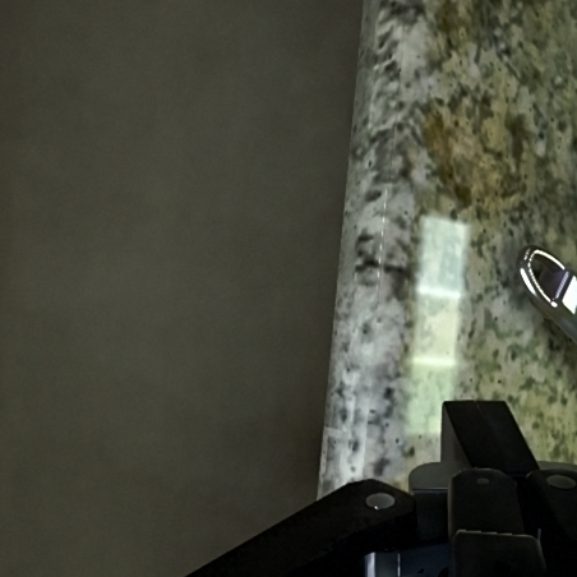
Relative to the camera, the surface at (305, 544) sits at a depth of 10.1 centimeters.
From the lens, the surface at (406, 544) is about 11.0 centimeters away.
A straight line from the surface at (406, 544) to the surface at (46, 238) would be 30.1 centimeters long.
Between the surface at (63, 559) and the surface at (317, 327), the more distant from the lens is the surface at (317, 327).
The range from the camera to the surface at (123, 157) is 39.2 centimeters.
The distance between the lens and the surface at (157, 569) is 39.9 centimeters.
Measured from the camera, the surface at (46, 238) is 36.8 centimeters away.
